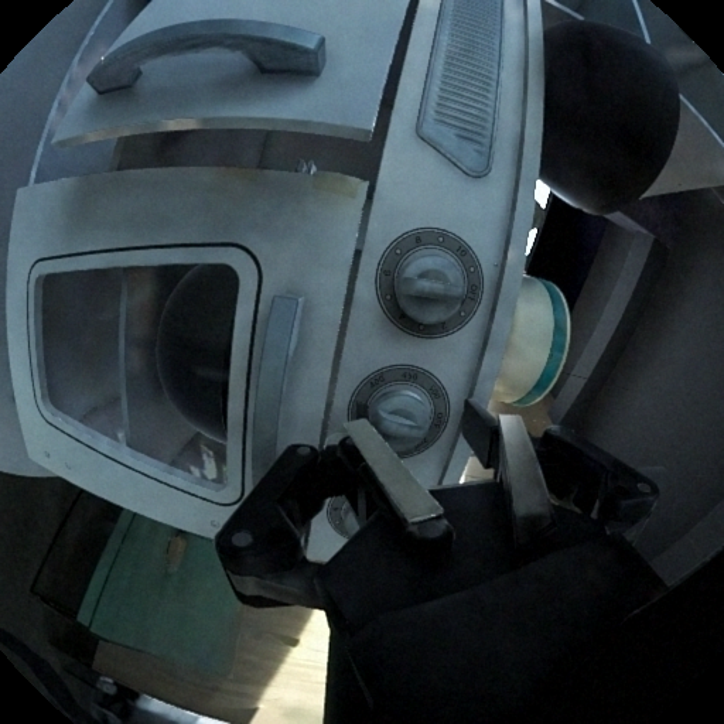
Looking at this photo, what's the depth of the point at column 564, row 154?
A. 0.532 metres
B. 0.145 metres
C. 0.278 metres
B

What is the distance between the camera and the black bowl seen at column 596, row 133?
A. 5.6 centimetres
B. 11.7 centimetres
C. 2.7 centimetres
B

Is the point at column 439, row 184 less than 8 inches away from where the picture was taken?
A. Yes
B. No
A

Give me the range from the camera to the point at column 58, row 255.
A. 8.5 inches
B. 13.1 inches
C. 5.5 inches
C

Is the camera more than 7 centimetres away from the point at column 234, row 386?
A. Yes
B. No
A

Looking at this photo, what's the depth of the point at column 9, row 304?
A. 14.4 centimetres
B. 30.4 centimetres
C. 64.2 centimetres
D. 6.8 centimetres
A

